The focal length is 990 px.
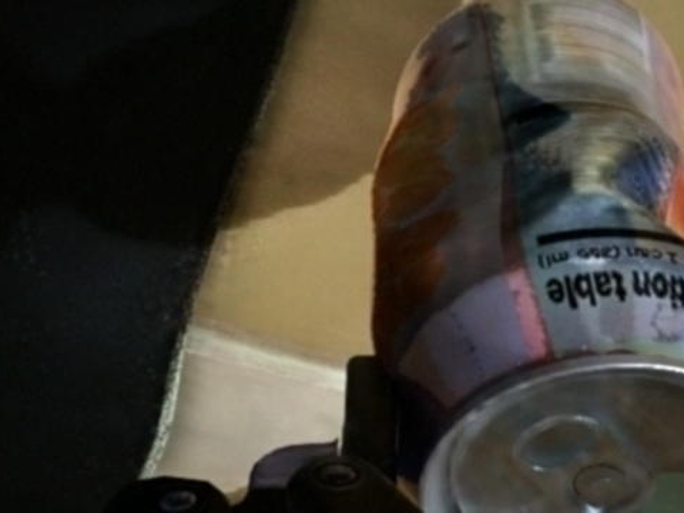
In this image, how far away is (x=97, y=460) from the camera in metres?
0.374

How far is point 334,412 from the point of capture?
1.199 feet

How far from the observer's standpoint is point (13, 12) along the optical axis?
29.2 centimetres

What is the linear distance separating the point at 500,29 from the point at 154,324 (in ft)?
0.613

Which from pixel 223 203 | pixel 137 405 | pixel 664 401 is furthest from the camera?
pixel 137 405

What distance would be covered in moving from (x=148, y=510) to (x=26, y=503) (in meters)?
0.313

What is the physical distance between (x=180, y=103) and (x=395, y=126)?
13.2 cm

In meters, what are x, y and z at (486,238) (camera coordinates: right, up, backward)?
(0.021, 0.003, -0.145)

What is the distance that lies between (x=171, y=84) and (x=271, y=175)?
0.045m

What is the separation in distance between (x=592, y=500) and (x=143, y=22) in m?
0.203

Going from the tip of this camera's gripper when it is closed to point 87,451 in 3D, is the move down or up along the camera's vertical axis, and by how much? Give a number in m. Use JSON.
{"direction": "down", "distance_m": 0.048}

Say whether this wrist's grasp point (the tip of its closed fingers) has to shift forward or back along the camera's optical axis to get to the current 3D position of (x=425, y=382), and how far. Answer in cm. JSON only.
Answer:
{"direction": "back", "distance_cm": 2.5}

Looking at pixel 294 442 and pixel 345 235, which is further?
pixel 294 442

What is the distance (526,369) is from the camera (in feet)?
0.429

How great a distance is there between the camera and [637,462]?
13.9cm

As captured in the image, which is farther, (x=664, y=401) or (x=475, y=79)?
(x=475, y=79)

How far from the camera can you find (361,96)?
0.306 metres

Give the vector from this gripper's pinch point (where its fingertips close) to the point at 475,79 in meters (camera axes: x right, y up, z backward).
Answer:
(-0.014, 0.057, -0.017)

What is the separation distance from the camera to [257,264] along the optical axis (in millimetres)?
349

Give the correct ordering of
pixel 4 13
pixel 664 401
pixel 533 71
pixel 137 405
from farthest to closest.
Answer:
pixel 137 405 → pixel 4 13 → pixel 533 71 → pixel 664 401

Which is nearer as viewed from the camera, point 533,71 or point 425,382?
point 425,382

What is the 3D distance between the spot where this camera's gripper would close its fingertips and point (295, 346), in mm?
208

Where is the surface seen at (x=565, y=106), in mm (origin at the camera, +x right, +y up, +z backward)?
(38, 26, -168)

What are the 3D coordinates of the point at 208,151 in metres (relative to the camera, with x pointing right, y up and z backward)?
(-0.042, 0.033, -0.316)

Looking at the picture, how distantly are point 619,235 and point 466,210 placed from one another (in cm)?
2.8

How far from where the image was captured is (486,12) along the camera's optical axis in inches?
7.99

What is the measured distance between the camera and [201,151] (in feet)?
1.038
